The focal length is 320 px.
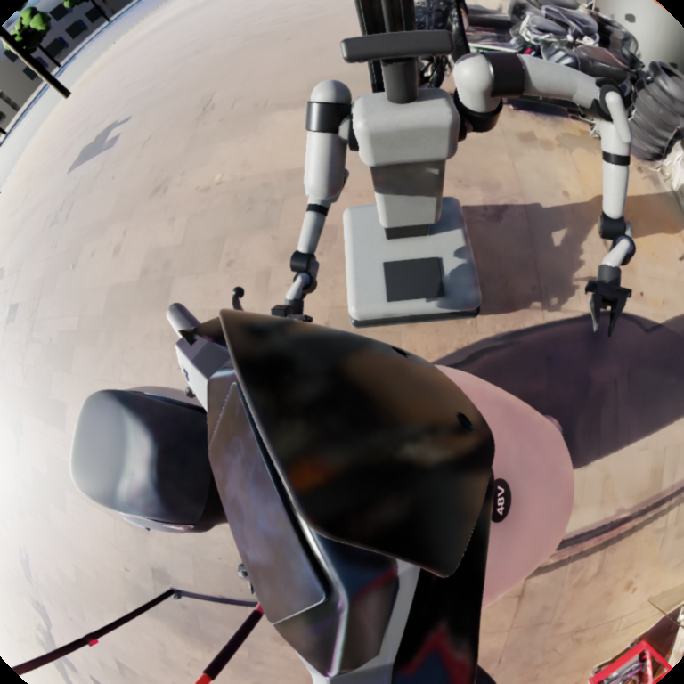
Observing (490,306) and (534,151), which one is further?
(534,151)

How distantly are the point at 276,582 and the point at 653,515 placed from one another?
1.726m

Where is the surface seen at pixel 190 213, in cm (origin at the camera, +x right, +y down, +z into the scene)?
(-89.4, -75.7, 163.6)

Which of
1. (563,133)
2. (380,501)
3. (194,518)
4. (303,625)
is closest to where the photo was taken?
(380,501)

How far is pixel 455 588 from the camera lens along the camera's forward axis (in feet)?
0.402

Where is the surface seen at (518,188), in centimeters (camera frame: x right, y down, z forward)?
(85.9, -74.7, 126.9)

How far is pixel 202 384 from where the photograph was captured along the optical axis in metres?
0.269

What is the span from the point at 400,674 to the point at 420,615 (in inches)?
1.44

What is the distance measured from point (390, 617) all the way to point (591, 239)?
1.674m

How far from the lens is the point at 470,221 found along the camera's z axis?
1280 millimetres

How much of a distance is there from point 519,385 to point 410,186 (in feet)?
2.818

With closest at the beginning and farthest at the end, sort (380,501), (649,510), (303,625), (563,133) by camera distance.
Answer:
(380,501) → (303,625) → (649,510) → (563,133)

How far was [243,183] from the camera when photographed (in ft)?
5.239

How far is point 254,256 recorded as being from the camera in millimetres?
1456

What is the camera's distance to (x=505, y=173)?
4.263ft

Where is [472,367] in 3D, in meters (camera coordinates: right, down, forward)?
(0.498, 0.097, 1.151)

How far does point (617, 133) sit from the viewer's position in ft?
1.140

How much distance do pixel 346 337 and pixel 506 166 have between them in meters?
1.652

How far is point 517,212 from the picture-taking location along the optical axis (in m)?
1.245

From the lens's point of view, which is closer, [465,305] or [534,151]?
[465,305]

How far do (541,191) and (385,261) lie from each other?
952 mm

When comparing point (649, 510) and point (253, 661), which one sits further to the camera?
point (253, 661)

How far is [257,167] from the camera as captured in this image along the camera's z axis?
1.604 metres
